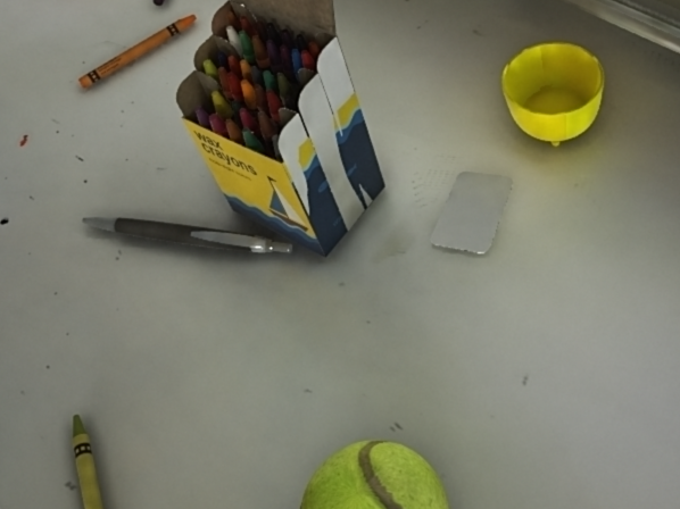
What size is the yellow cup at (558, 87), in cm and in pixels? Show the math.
True size ≈ 5.8 cm
Edge pixels: (510, 112), (601, 67)
Apparent size = √((601 - 510)² + (112 - 67)²) = 102 px
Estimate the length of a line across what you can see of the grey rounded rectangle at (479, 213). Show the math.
True size ≈ 3.4 cm
Edge pixels: (445, 201), (499, 220)
Apparent size = √((499 - 445)² + (220 - 201)²) = 57 px
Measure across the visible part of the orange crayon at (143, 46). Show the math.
True size ≈ 9.2 cm
Edge pixels: (80, 84), (195, 16)
Apparent size = √((195 - 80)² + (84 - 16)²) = 134 px
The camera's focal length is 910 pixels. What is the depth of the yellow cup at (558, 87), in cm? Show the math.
Distance = focal length · true size / apparent size = 910 · 5.8 / 102 = 51.7 cm
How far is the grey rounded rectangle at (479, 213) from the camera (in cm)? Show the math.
Distance = focal length · true size / apparent size = 910 · 3.4 / 57 = 54.3 cm
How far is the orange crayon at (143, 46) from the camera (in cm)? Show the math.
Distance = focal length · true size / apparent size = 910 · 9.2 / 134 = 62.5 cm
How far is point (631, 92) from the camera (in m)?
0.550
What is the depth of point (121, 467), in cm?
44.9
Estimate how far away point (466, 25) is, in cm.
61.1
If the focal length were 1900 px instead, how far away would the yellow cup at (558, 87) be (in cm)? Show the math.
Distance = focal length · true size / apparent size = 1900 · 5.8 / 102 = 108.0 cm
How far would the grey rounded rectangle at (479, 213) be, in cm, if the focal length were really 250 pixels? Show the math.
Distance = focal length · true size / apparent size = 250 · 3.4 / 57 = 14.9 cm
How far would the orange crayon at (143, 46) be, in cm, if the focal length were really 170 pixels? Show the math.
Distance = focal length · true size / apparent size = 170 · 9.2 / 134 = 11.7 cm
